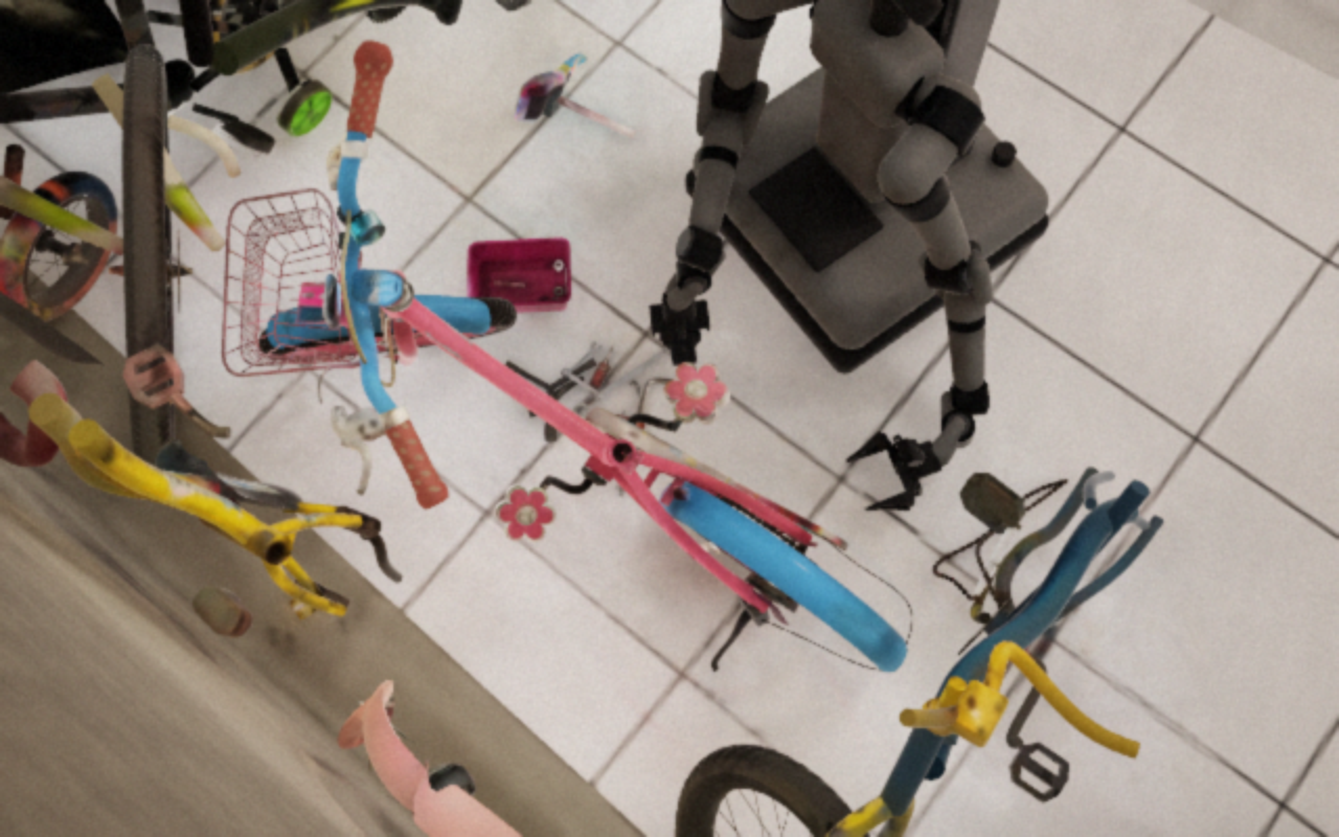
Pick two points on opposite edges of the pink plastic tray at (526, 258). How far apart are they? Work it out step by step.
True size ≈ 19.6 cm
Edges: (466, 278), (570, 273)
Size in the image = √((570 − 466)² + (278 − 273)²) = 104 px
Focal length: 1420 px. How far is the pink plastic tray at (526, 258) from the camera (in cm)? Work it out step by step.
Depth = focal length × true size ÷ size in the image = 1420 × 19.6 ÷ 104 = 267.6 cm
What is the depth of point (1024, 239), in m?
2.57
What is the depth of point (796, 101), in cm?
256.9
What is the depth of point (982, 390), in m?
2.43
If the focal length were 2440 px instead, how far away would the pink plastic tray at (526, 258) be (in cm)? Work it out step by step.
Depth = focal length × true size ÷ size in the image = 2440 × 19.6 ÷ 104 = 459.8 cm
